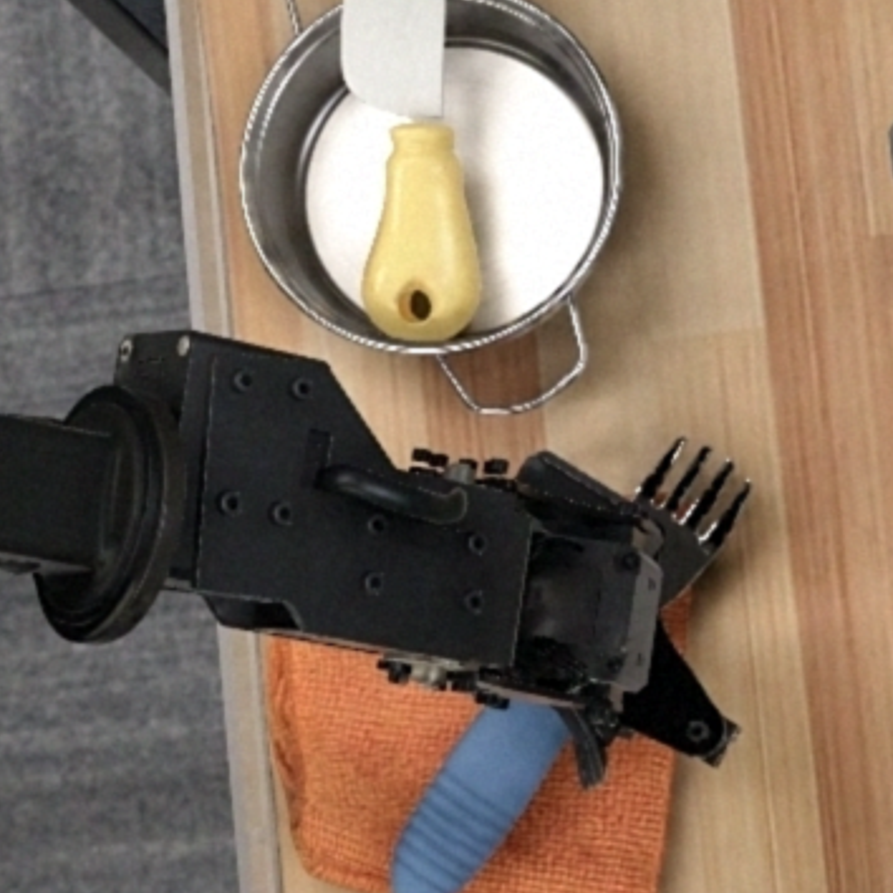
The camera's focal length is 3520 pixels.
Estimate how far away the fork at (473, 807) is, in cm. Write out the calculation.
Real size ≈ 2.2 cm
Endpoints: (433, 781), (509, 830)
Size in pixels = √((509 − 433)² + (830 − 781)²) = 90 px
Depth = focal length × real size / size in pixels = 3520 × 2.2 / 90 = 86.0 cm
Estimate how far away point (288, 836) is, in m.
0.89
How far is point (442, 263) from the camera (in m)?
0.88
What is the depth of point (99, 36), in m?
1.56
